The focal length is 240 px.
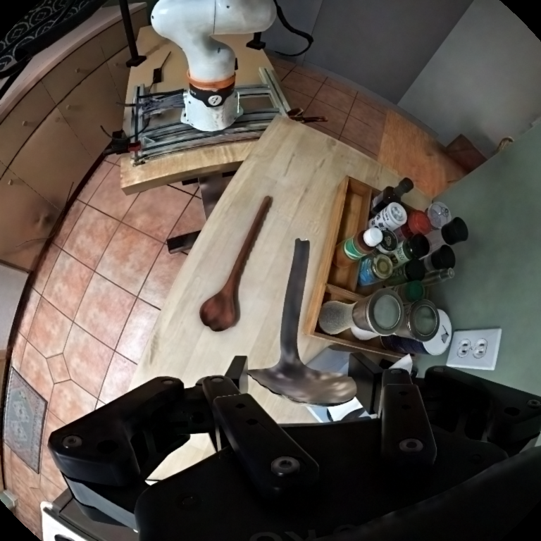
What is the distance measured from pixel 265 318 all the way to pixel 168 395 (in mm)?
404

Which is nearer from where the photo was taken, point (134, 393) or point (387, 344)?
point (134, 393)

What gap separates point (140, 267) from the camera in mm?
1329

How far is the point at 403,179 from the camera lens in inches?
16.22

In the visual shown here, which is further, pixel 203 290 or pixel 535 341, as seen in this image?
pixel 203 290

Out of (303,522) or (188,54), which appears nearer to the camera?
(303,522)

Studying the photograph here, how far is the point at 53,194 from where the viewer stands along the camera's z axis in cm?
106.6

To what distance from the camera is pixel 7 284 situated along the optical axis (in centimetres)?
87.7

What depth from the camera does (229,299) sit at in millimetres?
458

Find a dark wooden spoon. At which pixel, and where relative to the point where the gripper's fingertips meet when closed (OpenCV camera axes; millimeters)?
[220,320], offset (-111, 36, 314)

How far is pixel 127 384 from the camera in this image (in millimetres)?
1163

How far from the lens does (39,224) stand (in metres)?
1.04

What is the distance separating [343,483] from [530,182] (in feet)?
1.91

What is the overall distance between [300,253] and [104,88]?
174.0 centimetres

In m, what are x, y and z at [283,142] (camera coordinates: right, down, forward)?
(0.034, -0.332, 0.574)

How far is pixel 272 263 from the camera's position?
498 mm

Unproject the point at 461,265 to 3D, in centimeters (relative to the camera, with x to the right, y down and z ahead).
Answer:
(42.4, -1.0, 42.9)

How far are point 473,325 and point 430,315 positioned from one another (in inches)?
5.51
